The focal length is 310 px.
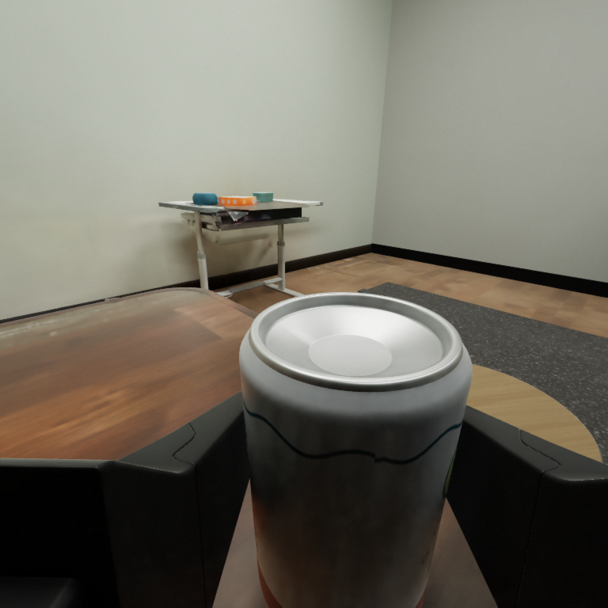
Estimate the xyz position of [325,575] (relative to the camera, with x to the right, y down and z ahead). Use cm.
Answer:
(0.5, 5.7, 6.6)

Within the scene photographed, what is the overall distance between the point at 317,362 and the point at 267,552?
49mm

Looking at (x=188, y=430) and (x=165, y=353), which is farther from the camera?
(x=165, y=353)

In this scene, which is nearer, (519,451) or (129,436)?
(519,451)

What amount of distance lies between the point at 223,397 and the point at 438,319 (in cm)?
15.7

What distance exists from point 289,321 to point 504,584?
0.238 feet

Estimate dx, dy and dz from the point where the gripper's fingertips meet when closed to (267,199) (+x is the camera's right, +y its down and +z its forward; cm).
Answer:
(-23.5, -69.1, 185.2)

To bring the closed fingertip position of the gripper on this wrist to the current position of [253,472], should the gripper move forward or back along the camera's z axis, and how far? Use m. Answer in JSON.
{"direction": "back", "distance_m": 0.035}

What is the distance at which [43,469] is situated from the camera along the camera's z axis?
0.03 meters

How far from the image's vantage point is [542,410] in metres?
0.55

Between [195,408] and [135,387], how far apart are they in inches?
1.95

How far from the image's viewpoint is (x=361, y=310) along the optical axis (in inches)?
3.61

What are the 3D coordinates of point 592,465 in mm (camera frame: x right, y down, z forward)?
(53, 29, 57)

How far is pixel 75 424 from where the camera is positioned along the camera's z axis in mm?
174

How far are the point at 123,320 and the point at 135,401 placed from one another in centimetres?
14.0

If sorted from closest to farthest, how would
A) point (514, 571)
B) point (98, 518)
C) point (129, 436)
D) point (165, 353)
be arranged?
point (98, 518) → point (514, 571) → point (129, 436) → point (165, 353)

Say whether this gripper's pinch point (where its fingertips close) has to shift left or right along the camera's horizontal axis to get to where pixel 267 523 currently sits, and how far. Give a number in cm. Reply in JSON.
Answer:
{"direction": "left", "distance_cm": 1.8}

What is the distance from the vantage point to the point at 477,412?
8.2 cm

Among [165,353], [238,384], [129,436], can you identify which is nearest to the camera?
[129,436]

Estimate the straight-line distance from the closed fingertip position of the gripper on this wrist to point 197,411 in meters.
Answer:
0.11

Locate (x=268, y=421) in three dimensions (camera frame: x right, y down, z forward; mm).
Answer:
(-7, 22, 59)

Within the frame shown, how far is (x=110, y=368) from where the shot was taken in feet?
0.74

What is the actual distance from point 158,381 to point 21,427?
0.07 m

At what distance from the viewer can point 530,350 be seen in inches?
65.12

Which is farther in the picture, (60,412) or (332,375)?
(60,412)

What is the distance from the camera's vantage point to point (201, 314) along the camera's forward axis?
31.8 centimetres

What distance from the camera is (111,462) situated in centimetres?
3.5
